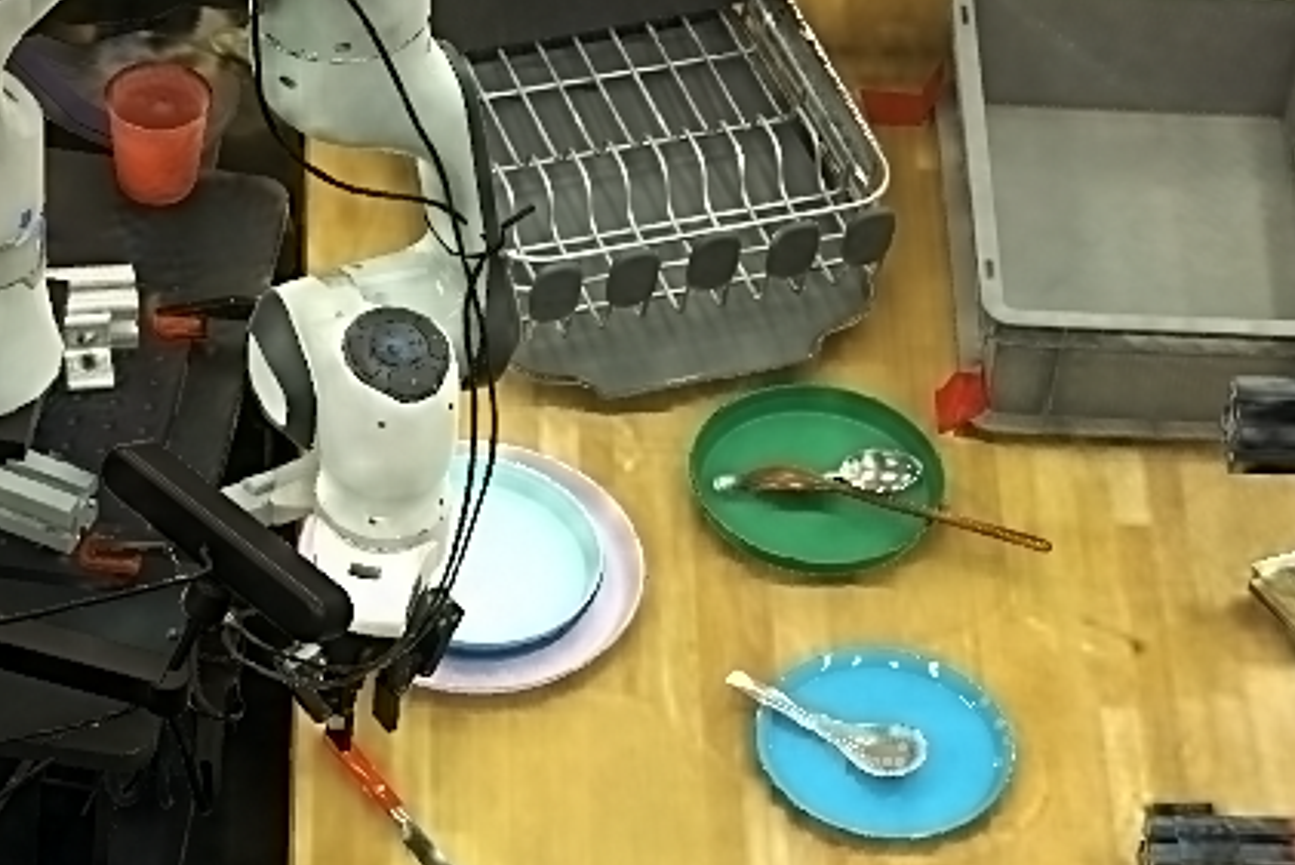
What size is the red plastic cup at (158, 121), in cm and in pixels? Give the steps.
True span ≈ 10.7 cm
Opposite edges: (158, 61), (158, 206)
Span in the image = 206 - 61 = 145 px
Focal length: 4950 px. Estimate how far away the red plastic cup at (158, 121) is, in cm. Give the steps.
Distance = focal length × true span / span in the image = 4950 × 10.7 / 145 = 365.3 cm
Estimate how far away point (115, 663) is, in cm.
280.3
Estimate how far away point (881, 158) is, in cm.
364.6
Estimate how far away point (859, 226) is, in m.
3.583
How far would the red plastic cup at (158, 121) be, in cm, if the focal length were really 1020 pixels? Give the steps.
Distance = focal length × true span / span in the image = 1020 × 10.7 / 145 = 75.3 cm
